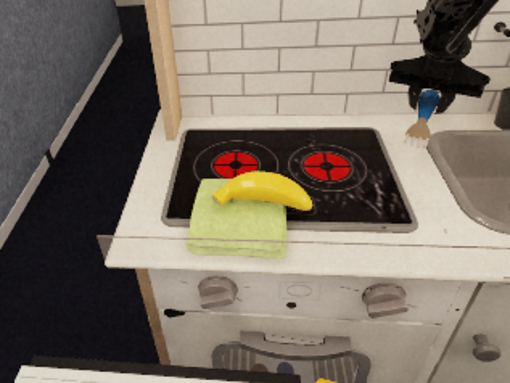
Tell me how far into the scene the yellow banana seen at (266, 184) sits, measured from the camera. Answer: 0.458 m.
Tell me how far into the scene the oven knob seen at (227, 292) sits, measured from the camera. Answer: 0.447 m.
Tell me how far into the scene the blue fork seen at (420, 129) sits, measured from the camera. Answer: 0.492 m.
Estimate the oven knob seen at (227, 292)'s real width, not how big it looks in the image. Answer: 0.043 m.
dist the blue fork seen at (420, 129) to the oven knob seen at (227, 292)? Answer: 0.298 m.
